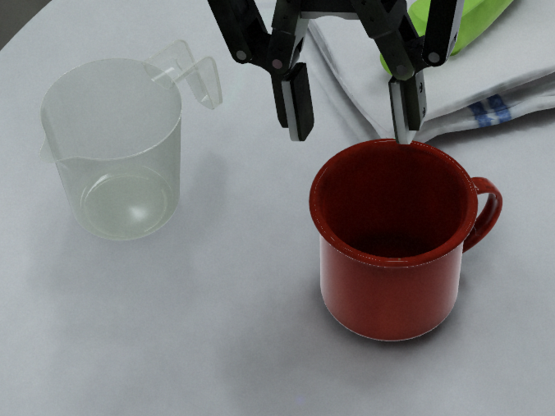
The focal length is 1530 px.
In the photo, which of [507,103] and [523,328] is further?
[507,103]

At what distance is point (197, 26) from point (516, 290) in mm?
301

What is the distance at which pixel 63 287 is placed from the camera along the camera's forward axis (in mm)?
895

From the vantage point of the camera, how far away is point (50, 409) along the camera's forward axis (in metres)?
0.84

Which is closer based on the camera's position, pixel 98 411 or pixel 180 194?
pixel 98 411

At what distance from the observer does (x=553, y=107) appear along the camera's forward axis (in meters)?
0.98

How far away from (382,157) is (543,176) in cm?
13.7

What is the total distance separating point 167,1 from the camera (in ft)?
3.47

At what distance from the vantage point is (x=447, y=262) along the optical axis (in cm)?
82.1

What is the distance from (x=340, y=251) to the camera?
803 mm

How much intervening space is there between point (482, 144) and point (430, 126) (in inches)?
1.41

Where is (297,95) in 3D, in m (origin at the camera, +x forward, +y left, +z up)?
(0.770, -0.010, 0.057)

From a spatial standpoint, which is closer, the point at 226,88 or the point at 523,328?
the point at 523,328

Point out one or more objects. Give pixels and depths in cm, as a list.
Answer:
- clear measuring cup (121,183): 86.3 cm
- red mug (405,271): 80.8 cm

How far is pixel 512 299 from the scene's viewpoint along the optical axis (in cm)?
88.0

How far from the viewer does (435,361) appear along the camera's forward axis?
85.3cm

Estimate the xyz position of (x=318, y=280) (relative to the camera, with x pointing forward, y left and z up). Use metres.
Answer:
(0.893, -0.024, -0.042)

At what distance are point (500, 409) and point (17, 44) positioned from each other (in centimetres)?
42.1
